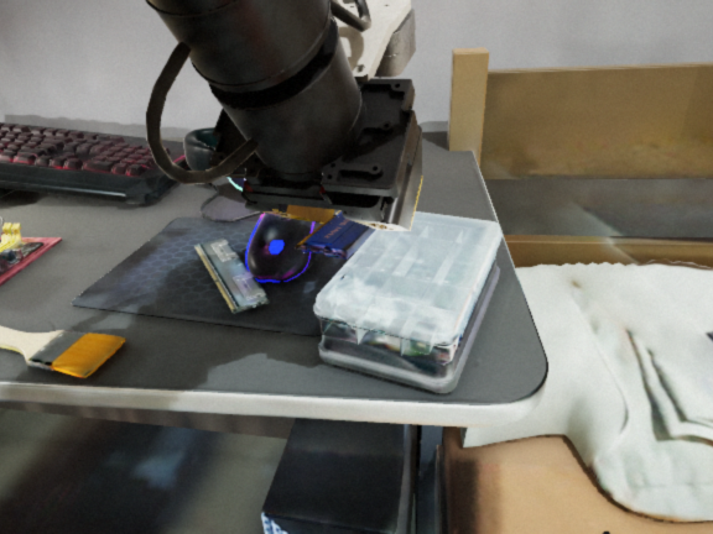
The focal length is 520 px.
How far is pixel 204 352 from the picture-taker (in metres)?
0.362

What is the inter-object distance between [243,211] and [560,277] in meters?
0.469

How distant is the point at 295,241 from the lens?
442mm

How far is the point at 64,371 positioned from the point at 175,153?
0.425m

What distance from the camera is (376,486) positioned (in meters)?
0.661

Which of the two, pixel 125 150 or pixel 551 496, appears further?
pixel 125 150

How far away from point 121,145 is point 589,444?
0.708m

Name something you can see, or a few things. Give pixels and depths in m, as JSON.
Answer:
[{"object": "black keyboard", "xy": [76, 168], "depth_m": 0.623}, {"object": "blue ram stick", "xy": [337, 240], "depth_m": 0.300}, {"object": "clear plastic case", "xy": [422, 315], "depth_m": 0.307}, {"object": "paintbrush", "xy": [66, 344], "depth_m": 0.363}]

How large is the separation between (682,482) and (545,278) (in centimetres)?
29.6

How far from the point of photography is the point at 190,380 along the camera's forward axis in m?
0.338

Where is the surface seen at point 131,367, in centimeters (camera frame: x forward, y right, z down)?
(35.0, -15.4, 6.9)

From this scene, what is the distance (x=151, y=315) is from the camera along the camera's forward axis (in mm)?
401

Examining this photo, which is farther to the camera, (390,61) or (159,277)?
(159,277)

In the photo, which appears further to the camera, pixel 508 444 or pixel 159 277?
pixel 508 444

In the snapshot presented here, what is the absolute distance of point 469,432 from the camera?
0.696 m

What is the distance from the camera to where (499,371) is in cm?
33.8

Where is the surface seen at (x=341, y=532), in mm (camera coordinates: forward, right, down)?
(616, -19, 314)

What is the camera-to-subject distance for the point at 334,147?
0.756ft
